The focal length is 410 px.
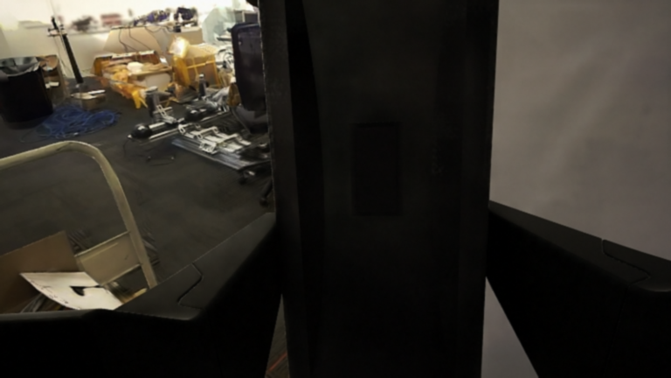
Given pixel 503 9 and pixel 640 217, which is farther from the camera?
pixel 640 217

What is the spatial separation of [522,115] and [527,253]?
159mm

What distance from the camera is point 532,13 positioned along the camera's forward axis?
194 mm

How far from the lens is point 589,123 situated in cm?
21.0

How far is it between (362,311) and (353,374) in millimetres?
18

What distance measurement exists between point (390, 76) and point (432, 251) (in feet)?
0.130

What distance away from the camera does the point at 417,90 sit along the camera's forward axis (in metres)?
0.084

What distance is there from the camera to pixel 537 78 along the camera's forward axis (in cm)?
20.7

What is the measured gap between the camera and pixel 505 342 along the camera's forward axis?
30.1cm

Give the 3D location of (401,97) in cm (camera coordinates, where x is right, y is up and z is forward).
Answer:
(1.4, 1.9, 8.4)

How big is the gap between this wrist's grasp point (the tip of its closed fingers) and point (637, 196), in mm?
191

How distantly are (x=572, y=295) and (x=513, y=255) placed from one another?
0.059 ft

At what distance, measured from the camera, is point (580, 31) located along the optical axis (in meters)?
0.192

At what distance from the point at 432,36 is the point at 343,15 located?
1.8 centimetres

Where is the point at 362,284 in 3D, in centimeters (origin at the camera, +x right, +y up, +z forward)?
(0.6, -2.3, 9.6)

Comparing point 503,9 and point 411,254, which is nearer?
point 411,254

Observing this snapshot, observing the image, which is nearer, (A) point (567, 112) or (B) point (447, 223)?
(B) point (447, 223)

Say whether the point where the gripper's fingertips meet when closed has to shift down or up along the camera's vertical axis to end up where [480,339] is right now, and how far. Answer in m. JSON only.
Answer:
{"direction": "down", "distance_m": 0.025}

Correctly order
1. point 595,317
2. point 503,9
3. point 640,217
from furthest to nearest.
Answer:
point 640,217, point 503,9, point 595,317

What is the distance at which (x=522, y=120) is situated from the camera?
0.720 feet

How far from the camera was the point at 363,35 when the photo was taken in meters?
0.083

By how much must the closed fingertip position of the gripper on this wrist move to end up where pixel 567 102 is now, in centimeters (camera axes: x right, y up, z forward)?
(11.0, 5.4, 9.8)

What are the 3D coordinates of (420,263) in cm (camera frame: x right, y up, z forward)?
(1.9, -1.7, 9.3)

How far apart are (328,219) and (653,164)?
0.205 m

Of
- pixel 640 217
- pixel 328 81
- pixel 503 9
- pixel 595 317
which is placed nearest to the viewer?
pixel 595 317

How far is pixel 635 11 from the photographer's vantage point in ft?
0.597

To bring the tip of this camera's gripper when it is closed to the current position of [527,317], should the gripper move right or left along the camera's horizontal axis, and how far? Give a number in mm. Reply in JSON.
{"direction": "right", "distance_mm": 31}
